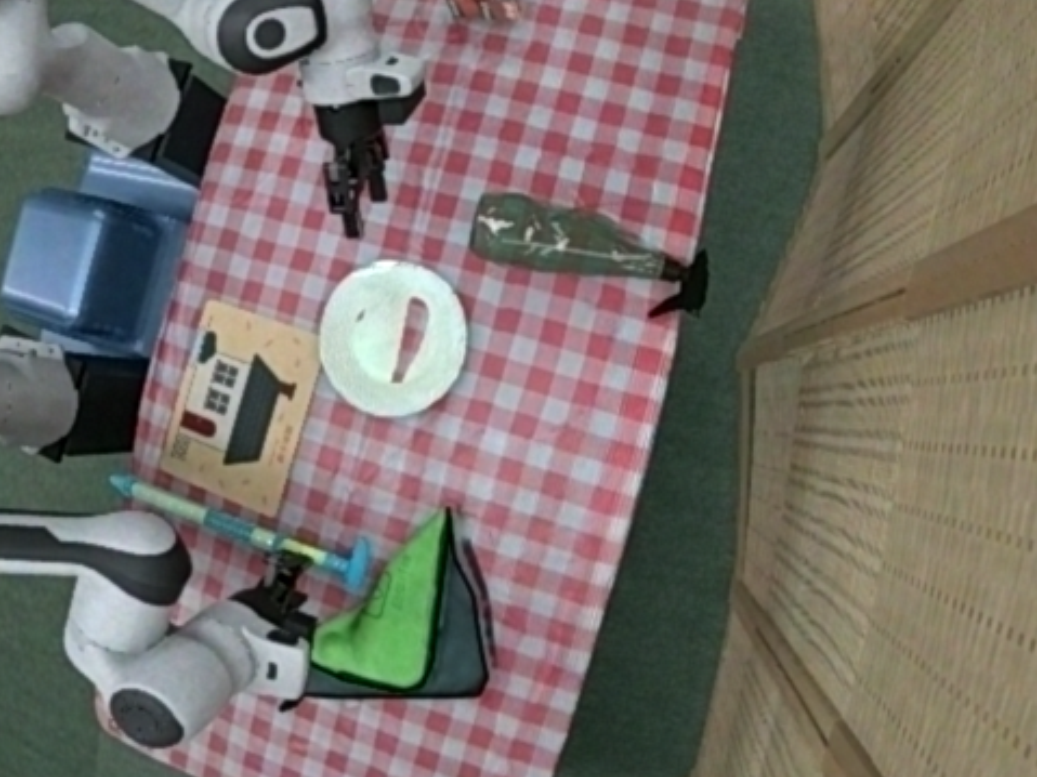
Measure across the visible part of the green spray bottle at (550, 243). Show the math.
Physical size ~ 22.8 cm
Opposite edges: (474, 216), (646, 279)
Apparent size = sqrt((646 - 474)**2 + (279 - 216)**2) = 183 px
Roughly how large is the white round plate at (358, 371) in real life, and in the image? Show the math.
Physical size ~ 20.3 cm
Opposite edges: (338, 391), (446, 283)
Apparent size = sqrt((446 - 338)**2 + (391 - 283)**2) = 153 px
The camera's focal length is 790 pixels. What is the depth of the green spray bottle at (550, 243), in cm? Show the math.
Depth = focal length * physical size / apparent size = 790 * 22.8 / 183 = 98.4 cm
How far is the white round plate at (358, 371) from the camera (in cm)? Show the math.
Depth = focal length * physical size / apparent size = 790 * 20.3 / 153 = 104.8 cm
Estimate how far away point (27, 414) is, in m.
1.016
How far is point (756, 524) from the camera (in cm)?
147.9
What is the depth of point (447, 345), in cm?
101.6
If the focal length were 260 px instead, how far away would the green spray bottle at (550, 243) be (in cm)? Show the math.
Depth = focal length * physical size / apparent size = 260 * 22.8 / 183 = 32.4 cm
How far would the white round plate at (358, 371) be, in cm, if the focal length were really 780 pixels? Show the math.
Depth = focal length * physical size / apparent size = 780 * 20.3 / 153 = 103.5 cm
